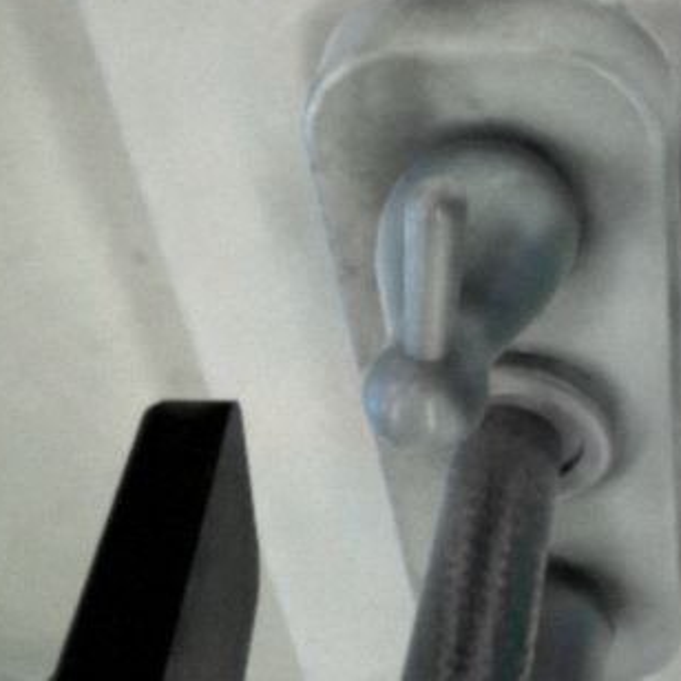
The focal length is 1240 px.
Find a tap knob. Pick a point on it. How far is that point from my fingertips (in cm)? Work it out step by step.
Where the fingertips would meet: at (484, 471), depth ≈ 10.6 cm
Tap knob: at (474, 244), depth ≈ 17.1 cm
Forward = object depth − fingertip depth = 17.1 − 10.6 = 6.5 cm
Right of the fingertips ≈ 0.0 cm
Down from the fingertips ≈ -2.0 cm
Straight-line distance = √(forward² + right² + down²) = √(6.5² + 0.0² + (-2.0)²) = 6.8 cm
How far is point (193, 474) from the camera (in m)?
0.090
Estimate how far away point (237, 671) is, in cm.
9.8
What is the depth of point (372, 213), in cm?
20.0
